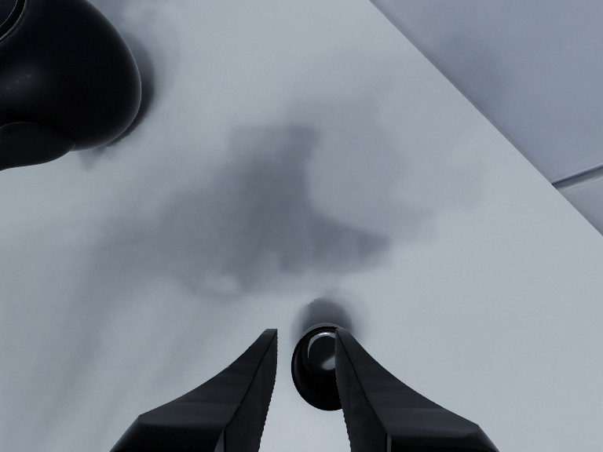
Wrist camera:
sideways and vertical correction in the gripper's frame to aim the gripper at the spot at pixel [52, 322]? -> 0.217 m left, then 0.027 m down
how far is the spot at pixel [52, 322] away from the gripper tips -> roughly 0.228 m
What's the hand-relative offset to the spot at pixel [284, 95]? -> 0.024 m left, then 0.185 m up, then 0.128 m forward
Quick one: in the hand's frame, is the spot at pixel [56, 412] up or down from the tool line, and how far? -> 0.091 m down
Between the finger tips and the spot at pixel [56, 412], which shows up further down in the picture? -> the spot at pixel [56, 412]
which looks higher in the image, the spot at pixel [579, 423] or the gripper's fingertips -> the gripper's fingertips
